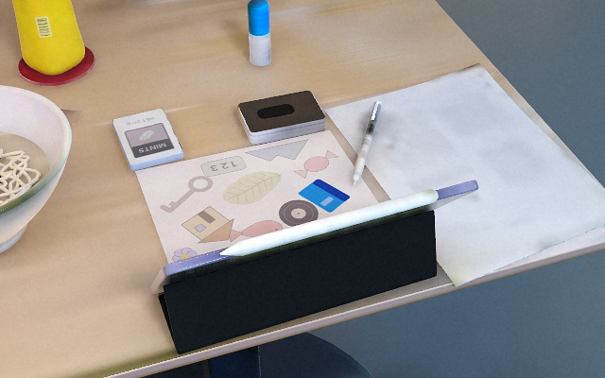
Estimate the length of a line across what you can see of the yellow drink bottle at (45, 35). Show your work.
True size ≈ 7.0 cm
Endpoints: (20, 40), (79, 29)
Size in the image = √((79 − 20)² + (40 − 29)²) = 60 px
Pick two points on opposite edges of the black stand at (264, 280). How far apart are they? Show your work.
True size ≈ 24.7 cm
Endpoints: (163, 311), (434, 229)
Size in the image = √((434 − 163)² + (311 − 229)²) = 283 px
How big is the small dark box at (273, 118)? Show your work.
True size ≈ 9.0 cm
Endpoints: (242, 125), (321, 109)
Size in the image = √((321 − 242)² + (125 − 109)²) = 81 px
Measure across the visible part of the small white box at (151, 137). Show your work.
True size ≈ 5.9 cm
Endpoints: (121, 145), (174, 132)
Size in the image = √((174 − 121)² + (145 − 132)²) = 55 px
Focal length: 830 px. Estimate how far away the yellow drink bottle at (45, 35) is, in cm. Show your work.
Distance = focal length × true size / size in the image = 830 × 7.0 / 60 = 96.8 cm
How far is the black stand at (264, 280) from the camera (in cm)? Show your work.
Distance = focal length × true size / size in the image = 830 × 24.7 / 283 = 72.4 cm
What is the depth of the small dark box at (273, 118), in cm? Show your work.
Distance = focal length × true size / size in the image = 830 × 9.0 / 81 = 92.2 cm
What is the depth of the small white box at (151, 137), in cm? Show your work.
Distance = focal length × true size / size in the image = 830 × 5.9 / 55 = 89.0 cm
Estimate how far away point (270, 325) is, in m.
0.720
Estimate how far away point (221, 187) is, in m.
0.854
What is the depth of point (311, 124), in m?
0.914
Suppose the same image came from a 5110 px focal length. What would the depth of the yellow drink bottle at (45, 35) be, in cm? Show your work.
Distance = focal length × true size / size in the image = 5110 × 7.0 / 60 = 596.2 cm
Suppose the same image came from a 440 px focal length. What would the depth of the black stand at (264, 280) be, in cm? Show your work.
Distance = focal length × true size / size in the image = 440 × 24.7 / 283 = 38.4 cm
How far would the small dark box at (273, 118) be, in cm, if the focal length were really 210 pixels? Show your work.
Distance = focal length × true size / size in the image = 210 × 9.0 / 81 = 23.3 cm
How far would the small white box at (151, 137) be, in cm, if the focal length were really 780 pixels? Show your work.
Distance = focal length × true size / size in the image = 780 × 5.9 / 55 = 83.7 cm
